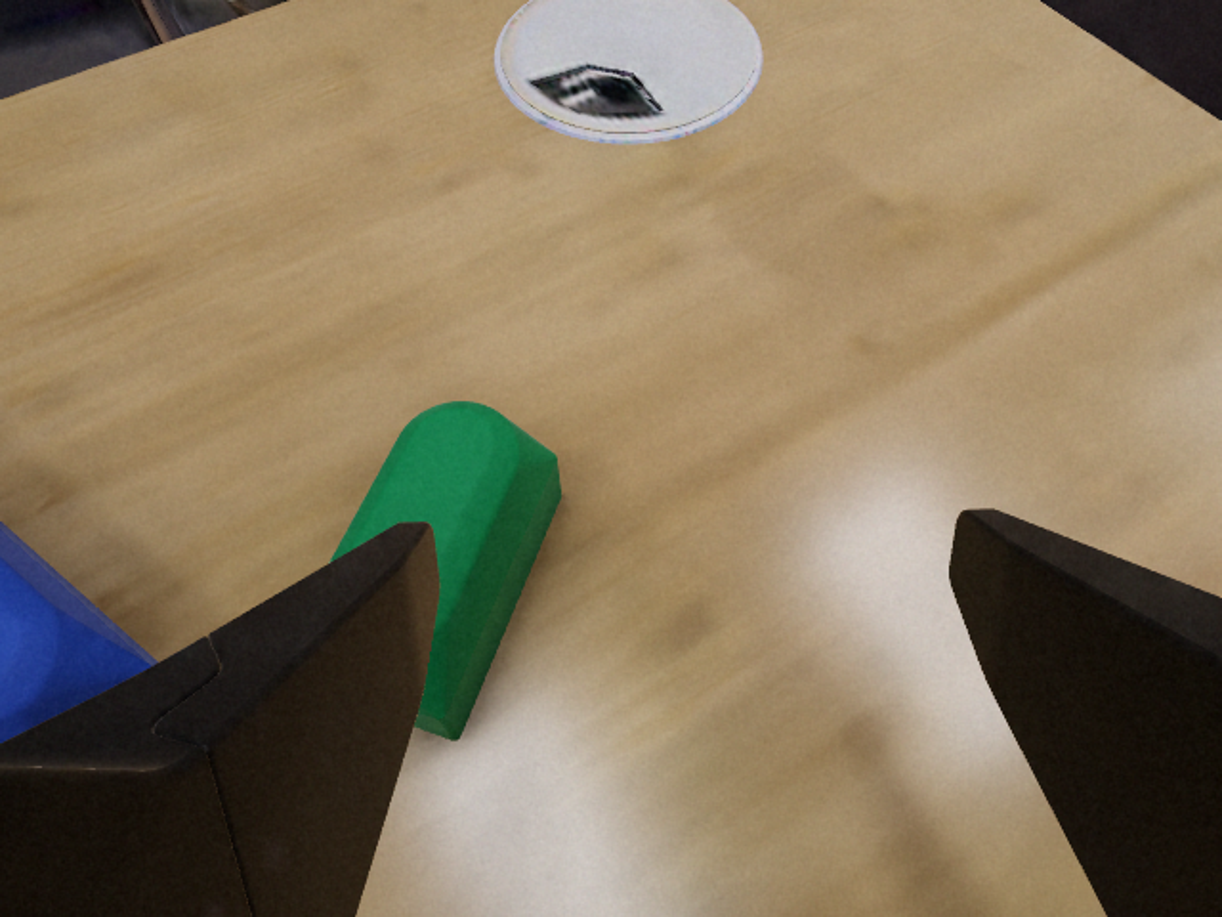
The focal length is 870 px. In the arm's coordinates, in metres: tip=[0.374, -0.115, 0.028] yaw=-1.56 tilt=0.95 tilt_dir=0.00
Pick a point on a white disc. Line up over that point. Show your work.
White disc: at (680, 67)
Spot straight below the gripper: (664, 726)
Error right in the image ≈ 0.017 m
Error up in the image ≈ 0.220 m
Image right, in the arm's axes = (cos(yaw), sin(yaw)) = (cos(-1.56), sin(-1.56)) = (0.011, -1.000)
Image up, in the arm's axes = (-sin(yaw), cos(yaw)) = (1.000, 0.011)
Move = error right × image right + error up × image up = 0.017 × (0.011, -1.000) + 0.220 × (1.000, 0.011) = (0.220, -0.015) m
New position = tip + move = (0.374, -0.115) + (0.220, -0.015) = (0.594, -0.130) m
Length of the move = √(0.220² + (-0.015)²) = 0.221 m
Lined up before moving (within 0.02 m)? 0.221 ≥ 0.02, so no
